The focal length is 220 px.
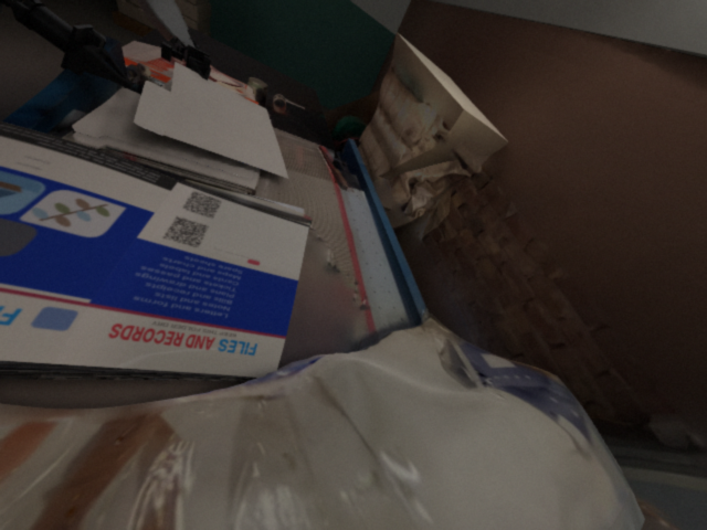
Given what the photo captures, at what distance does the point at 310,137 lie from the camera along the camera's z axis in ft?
4.986

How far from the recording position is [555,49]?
122.3 cm

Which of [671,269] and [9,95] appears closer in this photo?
[671,269]

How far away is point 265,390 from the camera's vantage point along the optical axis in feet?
1.106

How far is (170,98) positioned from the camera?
62.3 cm

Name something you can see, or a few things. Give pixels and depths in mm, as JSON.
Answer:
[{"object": "white flat sheet", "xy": [191, 120], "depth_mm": 616}, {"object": "flat printed cardboard", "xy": [209, 288], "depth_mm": 348}]

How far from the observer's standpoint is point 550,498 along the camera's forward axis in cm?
26.7

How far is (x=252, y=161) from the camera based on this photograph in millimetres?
664

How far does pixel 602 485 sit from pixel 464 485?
242 mm

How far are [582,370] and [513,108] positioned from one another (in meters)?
1.456

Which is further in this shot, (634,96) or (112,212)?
(634,96)

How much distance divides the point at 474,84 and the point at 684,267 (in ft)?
5.508

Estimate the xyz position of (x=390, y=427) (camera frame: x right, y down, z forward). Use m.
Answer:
(0.047, 0.207, 0.282)

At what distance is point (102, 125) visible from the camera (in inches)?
20.57

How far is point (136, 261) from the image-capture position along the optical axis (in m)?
0.315

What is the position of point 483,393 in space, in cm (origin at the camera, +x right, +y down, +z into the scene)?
(23.3, 23.1, 39.7)

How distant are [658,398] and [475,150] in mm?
1336

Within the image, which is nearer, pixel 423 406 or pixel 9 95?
pixel 423 406
